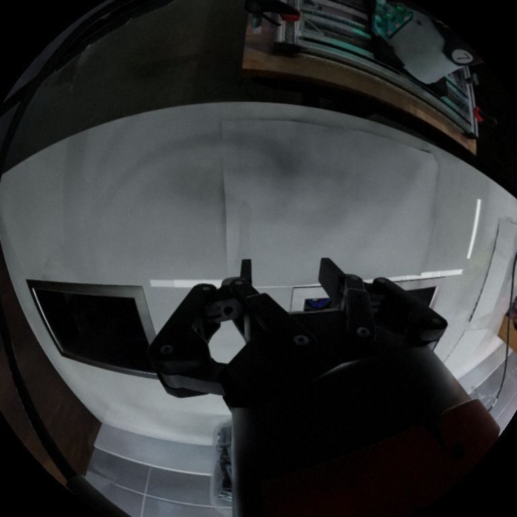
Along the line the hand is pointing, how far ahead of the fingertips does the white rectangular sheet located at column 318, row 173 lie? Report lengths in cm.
It's 5.4cm.
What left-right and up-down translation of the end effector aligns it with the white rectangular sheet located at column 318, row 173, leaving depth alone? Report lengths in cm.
Shift it 4.3cm to the right and 8.0cm up.
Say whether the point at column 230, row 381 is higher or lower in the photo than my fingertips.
The point at column 230, row 381 is lower in the photo.
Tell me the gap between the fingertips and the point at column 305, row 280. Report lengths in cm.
My estimate: 7.3cm.
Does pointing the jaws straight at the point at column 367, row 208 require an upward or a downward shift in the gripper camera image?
In the picture, up.
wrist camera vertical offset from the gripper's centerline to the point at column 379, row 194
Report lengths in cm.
Approximately 6.4cm up.
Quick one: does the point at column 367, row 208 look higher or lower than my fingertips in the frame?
The point at column 367, row 208 is higher in the frame.
